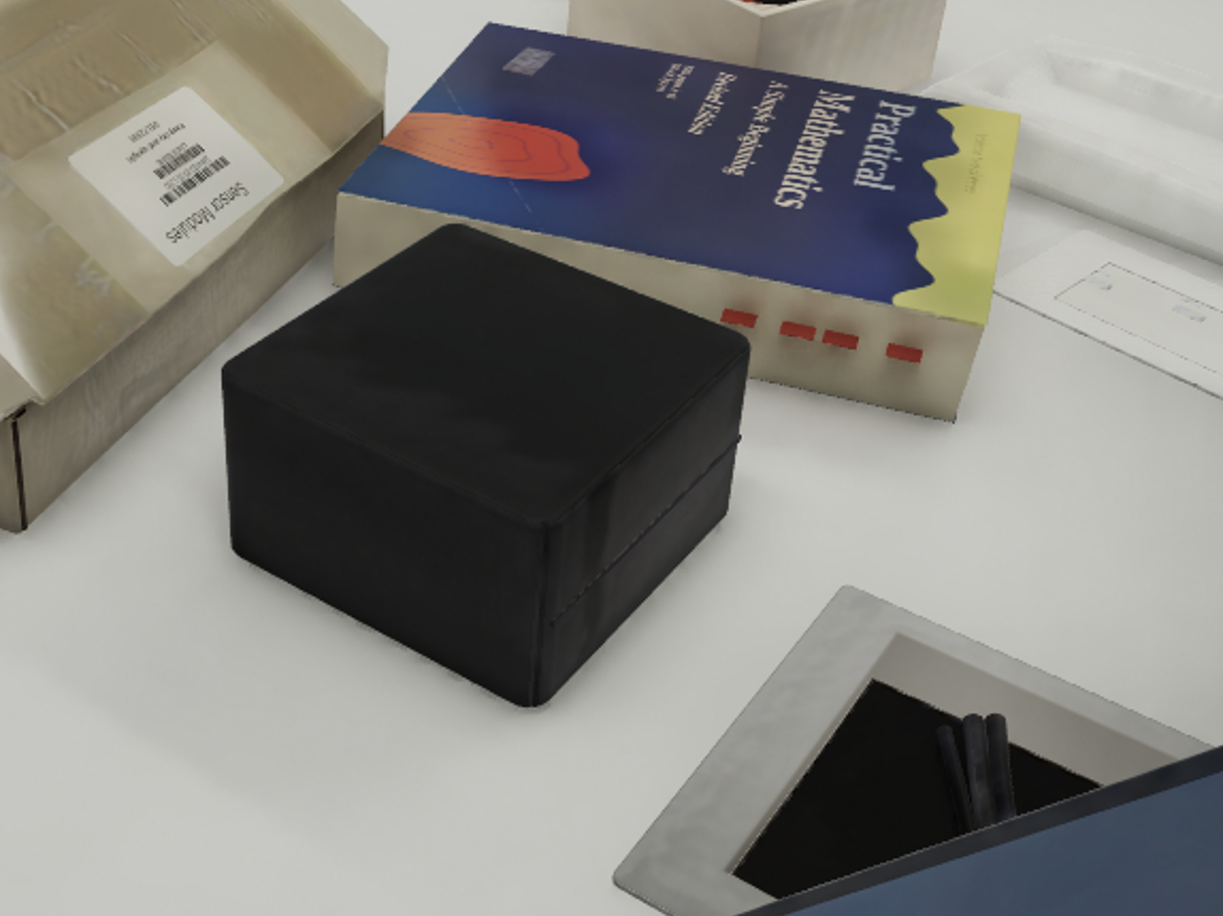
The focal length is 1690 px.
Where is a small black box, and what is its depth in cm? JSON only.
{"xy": [461, 478], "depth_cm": 45.0}
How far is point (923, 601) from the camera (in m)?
0.520
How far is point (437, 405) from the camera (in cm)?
47.7
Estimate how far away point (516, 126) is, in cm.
68.6
